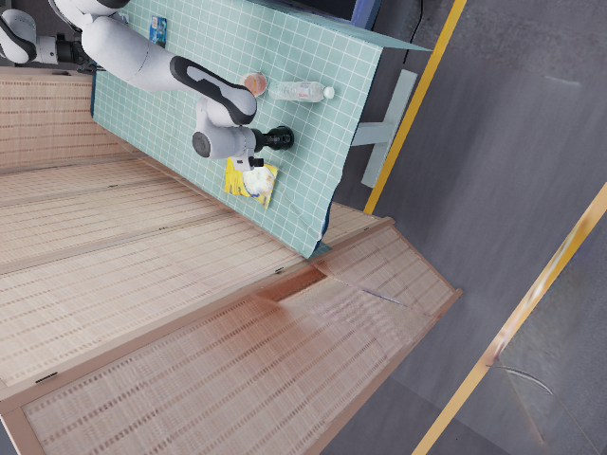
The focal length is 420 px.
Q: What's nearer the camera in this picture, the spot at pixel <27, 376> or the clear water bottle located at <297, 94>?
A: The spot at pixel <27, 376>
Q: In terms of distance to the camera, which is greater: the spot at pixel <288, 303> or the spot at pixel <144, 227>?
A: The spot at pixel <144, 227>
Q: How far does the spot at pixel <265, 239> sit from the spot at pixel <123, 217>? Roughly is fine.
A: 2 feet
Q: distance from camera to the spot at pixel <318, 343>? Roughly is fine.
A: 4 feet
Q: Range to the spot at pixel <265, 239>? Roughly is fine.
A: 5 feet
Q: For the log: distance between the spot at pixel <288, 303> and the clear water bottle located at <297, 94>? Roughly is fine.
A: 2 feet
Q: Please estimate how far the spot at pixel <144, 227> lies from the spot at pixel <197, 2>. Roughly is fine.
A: 3 feet
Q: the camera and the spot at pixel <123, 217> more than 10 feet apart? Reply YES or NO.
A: NO
